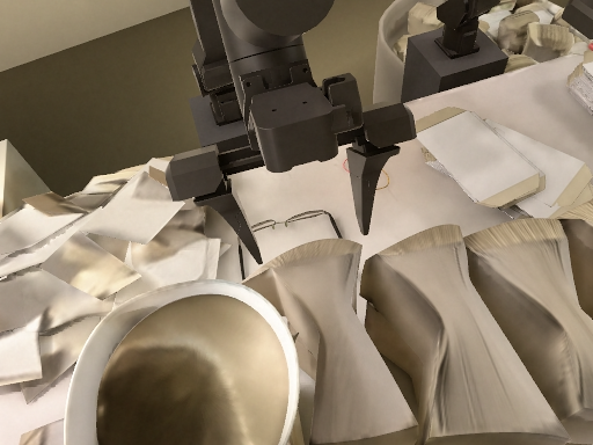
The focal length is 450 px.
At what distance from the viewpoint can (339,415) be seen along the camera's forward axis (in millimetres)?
323

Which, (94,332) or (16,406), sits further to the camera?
(16,406)

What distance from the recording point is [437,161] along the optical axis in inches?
27.35

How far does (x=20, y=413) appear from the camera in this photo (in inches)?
21.97

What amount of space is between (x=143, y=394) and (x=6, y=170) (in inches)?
38.25

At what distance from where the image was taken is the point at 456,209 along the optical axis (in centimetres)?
67.0

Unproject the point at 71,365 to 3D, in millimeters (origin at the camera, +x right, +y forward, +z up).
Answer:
(-286, 577, -181)

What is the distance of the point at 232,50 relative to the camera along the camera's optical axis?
316mm

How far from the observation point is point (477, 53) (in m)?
0.874

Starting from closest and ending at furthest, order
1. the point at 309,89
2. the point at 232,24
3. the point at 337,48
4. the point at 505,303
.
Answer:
the point at 232,24 → the point at 309,89 → the point at 505,303 → the point at 337,48

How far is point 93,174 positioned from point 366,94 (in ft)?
4.428

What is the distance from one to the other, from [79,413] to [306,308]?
176mm

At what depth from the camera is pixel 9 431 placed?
546mm

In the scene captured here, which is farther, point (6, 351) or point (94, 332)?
point (6, 351)

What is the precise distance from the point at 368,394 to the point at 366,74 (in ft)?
7.198

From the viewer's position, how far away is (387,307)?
0.447m

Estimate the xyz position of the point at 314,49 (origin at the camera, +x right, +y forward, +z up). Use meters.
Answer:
(0.098, 2.484, 0.946)

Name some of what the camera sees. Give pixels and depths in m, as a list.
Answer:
- black eyeglasses (256, 228): 0.668 m
